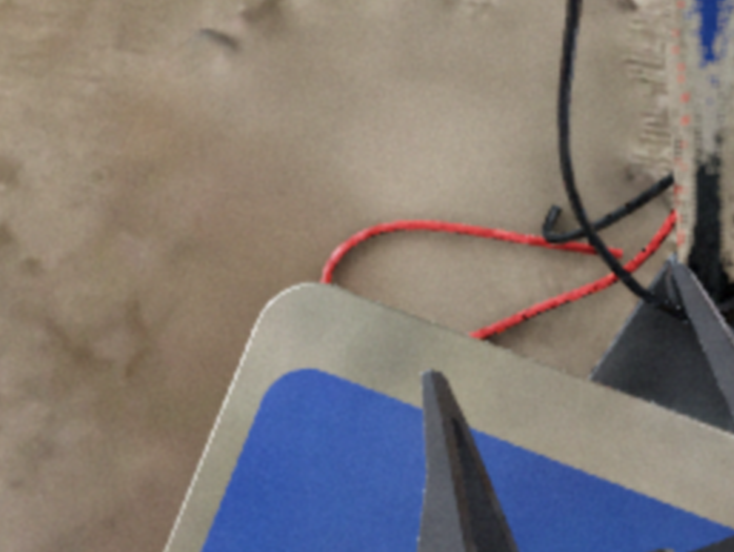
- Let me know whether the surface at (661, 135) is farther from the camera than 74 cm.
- yes
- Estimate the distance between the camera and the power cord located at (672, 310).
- 89.1 cm
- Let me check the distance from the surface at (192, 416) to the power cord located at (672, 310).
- 32.3 cm
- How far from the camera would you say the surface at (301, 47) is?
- 108.0 cm
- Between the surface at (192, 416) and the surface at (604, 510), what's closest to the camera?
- the surface at (604, 510)
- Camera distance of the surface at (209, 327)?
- 105.8 cm
